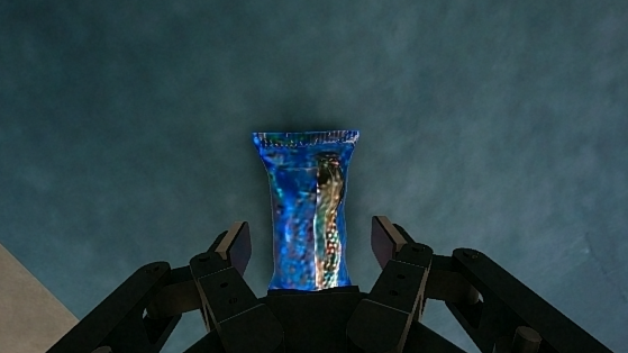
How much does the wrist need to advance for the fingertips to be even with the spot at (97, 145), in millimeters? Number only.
39
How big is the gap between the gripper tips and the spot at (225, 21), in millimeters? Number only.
134
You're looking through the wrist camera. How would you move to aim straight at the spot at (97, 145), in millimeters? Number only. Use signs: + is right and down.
(-142, -47)
